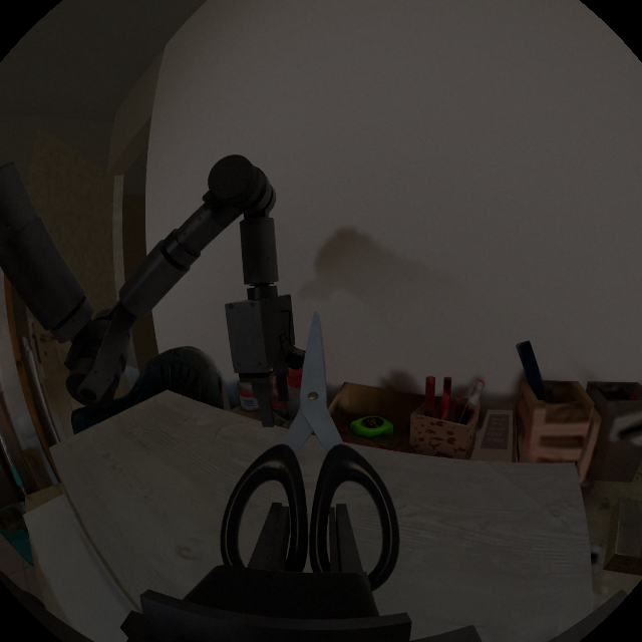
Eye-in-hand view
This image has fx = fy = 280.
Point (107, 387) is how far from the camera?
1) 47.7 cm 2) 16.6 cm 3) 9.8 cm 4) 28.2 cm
4
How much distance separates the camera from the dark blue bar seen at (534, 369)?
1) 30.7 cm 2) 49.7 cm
1
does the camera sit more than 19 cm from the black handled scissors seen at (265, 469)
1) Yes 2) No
2
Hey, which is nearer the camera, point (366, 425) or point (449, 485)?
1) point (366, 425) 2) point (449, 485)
2
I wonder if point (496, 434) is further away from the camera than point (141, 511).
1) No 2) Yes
2
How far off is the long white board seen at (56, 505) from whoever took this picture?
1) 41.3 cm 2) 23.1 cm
2
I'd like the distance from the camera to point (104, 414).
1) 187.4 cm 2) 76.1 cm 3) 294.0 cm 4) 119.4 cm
2
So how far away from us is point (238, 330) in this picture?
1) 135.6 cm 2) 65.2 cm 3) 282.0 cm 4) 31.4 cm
4
